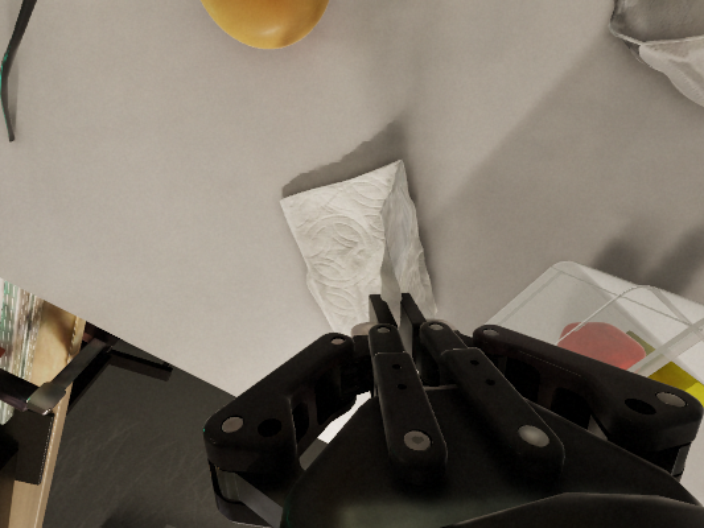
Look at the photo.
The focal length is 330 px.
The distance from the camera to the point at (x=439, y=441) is 7.2cm.
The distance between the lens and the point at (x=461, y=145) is 23.8cm.
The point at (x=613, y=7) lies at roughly 21.1cm from the camera.
